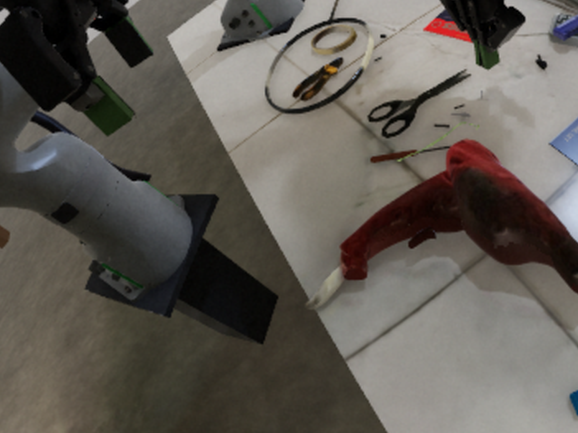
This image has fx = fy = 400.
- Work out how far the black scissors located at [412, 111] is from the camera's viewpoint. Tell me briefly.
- Roughly 19.6 inches from the viewpoint.
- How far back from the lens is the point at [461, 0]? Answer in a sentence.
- I'd estimate 14.3 inches.
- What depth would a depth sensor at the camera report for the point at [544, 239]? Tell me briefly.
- Close to 11.5 inches.
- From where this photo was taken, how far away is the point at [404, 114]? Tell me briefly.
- Approximately 19.8 inches.
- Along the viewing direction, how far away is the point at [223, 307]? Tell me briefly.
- About 28.0 inches from the camera.
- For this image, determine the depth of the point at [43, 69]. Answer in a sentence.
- I'd estimate 6.8 inches.
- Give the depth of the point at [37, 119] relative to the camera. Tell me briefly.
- 19.4 inches from the camera.
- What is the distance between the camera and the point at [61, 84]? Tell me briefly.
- Around 7.1 inches.
